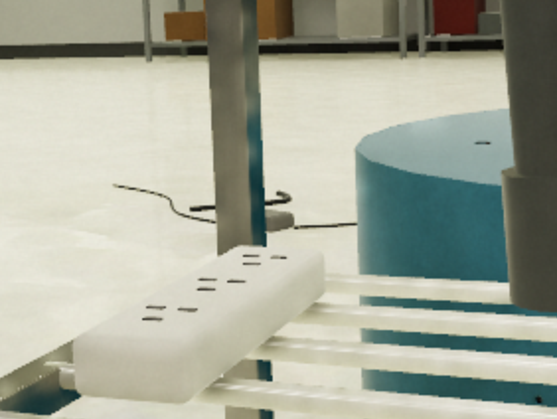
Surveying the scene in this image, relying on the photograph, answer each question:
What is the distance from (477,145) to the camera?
37.86 inches

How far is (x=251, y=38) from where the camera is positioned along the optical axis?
77.8cm

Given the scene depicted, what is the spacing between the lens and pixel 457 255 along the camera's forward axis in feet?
2.672

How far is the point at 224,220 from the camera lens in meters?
0.793

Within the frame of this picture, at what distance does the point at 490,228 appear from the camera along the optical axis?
78.6 centimetres

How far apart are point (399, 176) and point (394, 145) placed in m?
0.125

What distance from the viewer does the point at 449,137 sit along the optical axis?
3.331 ft

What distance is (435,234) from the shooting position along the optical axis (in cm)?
82.9

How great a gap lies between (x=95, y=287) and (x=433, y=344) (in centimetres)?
98.8

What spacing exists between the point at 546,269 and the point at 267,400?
5.81 inches

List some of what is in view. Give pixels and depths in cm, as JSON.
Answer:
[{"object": "white power strip", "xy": [210, 299], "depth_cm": 58.5}]

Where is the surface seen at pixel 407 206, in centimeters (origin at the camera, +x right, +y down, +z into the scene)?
(8.8, -0.2, 85.2)

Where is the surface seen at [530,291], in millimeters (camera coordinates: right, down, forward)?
(94, 31, 469)

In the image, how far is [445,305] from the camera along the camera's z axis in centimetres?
83.1

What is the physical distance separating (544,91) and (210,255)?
1.503 metres
